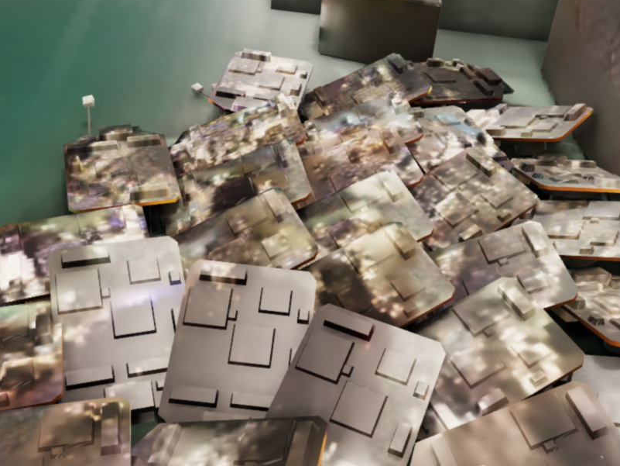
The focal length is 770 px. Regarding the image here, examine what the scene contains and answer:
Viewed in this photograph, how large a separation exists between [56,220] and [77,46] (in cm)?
17.5

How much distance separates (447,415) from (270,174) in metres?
0.117

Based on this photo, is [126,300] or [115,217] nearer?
[126,300]

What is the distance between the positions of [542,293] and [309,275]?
75 millimetres

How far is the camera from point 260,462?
0.625ft

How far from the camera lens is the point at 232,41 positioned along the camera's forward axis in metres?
0.430

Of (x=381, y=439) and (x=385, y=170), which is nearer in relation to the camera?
(x=381, y=439)

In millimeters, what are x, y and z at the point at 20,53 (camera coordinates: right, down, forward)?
(-149, -92, 400)

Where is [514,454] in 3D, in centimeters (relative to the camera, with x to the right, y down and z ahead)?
(5.4, 5.8, 20.3)

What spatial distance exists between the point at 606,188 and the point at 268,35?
0.223 m

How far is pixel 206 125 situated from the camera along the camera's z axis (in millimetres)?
335

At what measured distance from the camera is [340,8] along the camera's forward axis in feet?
1.320

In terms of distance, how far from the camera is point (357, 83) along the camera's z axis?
36.7cm

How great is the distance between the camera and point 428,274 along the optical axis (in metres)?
0.246

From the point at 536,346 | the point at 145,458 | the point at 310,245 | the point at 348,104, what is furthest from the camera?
the point at 348,104

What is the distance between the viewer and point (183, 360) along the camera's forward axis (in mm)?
224

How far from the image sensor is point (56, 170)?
31.8 centimetres

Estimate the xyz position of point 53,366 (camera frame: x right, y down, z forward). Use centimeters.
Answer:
(-7.1, 3.7, 21.6)

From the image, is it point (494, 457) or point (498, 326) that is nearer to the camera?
point (494, 457)

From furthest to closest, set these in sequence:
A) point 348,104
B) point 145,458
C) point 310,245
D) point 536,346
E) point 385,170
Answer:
point 348,104, point 385,170, point 310,245, point 536,346, point 145,458

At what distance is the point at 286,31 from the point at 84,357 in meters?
0.274

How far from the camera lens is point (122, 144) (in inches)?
12.30

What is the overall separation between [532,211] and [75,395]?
0.589 feet
